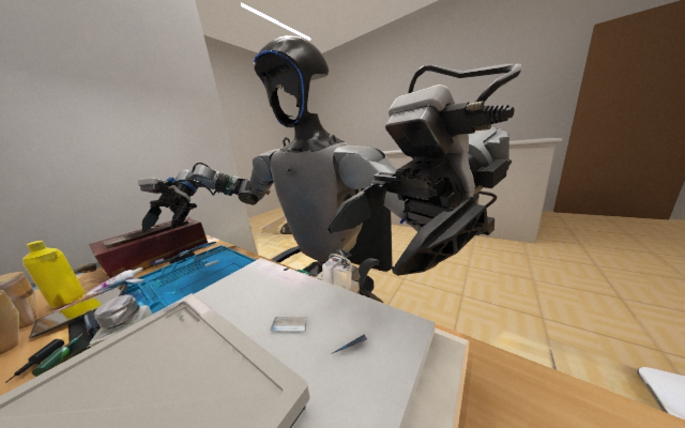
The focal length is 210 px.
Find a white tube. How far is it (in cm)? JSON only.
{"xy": [124, 277], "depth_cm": 55.4}
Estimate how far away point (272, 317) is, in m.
0.236
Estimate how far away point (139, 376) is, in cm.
16.4
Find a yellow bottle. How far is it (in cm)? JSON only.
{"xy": [51, 280], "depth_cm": 48.6}
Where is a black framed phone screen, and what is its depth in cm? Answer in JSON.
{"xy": [100, 299], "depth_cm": 48.4}
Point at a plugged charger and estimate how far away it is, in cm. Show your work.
Position in the image: (331, 273)
Edge pixels: (322, 268), (351, 270)
Apparent size = sqrt((351 - 322)^2 + (270 - 268)^2) = 29 px
Real size: about 6.0 cm
Distance from the camera = focal length * real size / apparent size = 210 * 6.0 / 29 = 43.4 cm
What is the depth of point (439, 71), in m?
0.186
